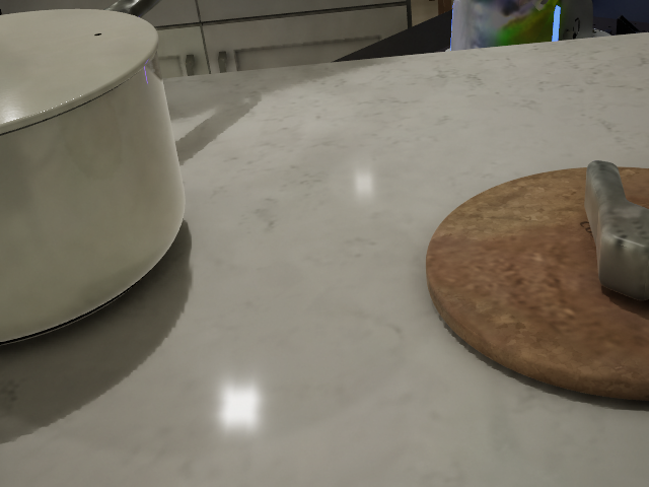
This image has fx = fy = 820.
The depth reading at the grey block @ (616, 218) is 36.6 centimeters.
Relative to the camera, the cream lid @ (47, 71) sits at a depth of 39.2 centimeters.
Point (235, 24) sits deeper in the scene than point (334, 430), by 137.5 centimeters.
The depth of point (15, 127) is 34.2 centimeters.
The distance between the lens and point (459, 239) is 41.9 centimeters.
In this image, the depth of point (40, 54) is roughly 41.7 centimeters.
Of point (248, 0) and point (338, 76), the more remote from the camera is point (248, 0).
